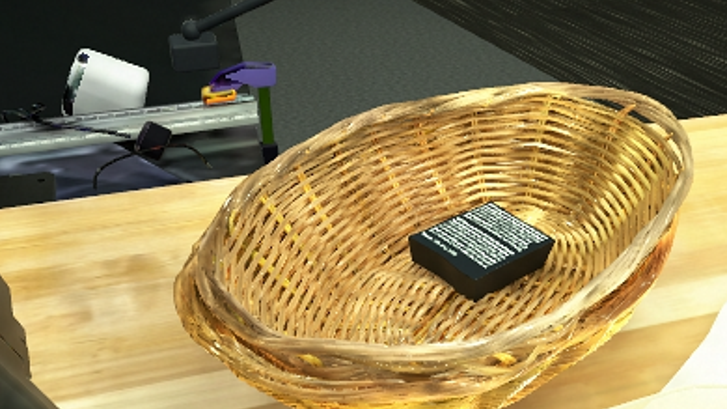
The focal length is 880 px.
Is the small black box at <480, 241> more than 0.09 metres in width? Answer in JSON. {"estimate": false}
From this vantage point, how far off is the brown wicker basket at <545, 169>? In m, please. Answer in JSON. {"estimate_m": 0.441}
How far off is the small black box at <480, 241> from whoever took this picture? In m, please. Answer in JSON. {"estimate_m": 0.382}
